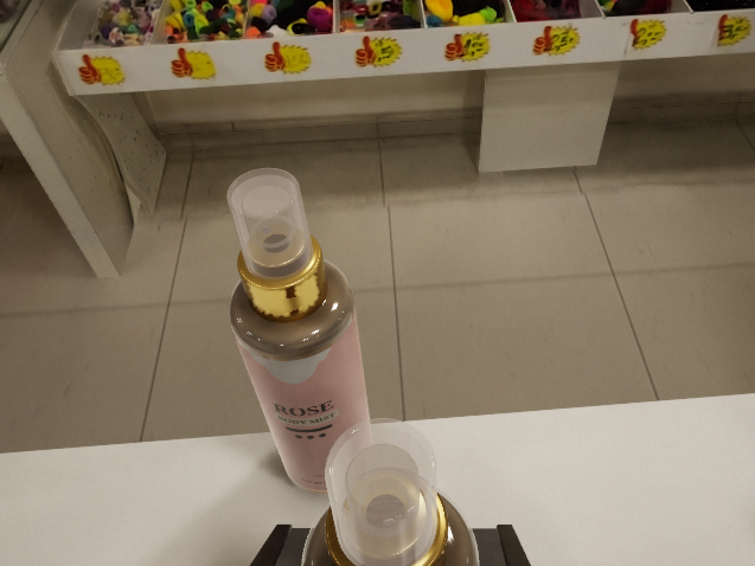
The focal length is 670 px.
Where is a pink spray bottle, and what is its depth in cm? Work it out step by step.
Pixel: (327, 390)
Edges: (251, 379), (361, 355)
Size in pixels = sqrt((361 - 251)**2 + (379 - 355)**2) = 113 px
Actual size ~ 4.0 cm
Depth = focal length * actual size / size in pixels = 670 * 4.0 / 113 = 23.7 cm
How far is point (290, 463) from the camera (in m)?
0.281
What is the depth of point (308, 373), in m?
0.223
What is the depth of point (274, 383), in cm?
22.7
